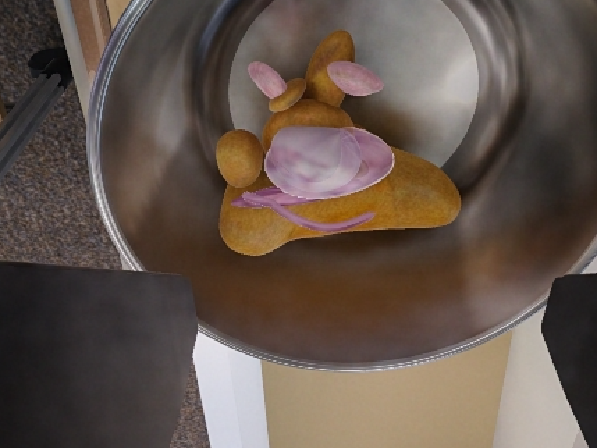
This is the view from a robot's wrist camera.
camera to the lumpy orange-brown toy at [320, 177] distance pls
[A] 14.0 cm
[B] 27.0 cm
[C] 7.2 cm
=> A
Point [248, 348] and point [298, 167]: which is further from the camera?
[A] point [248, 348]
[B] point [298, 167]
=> A
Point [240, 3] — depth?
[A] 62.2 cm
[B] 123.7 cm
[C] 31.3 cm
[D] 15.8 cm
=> D
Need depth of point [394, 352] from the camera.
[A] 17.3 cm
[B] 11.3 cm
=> A
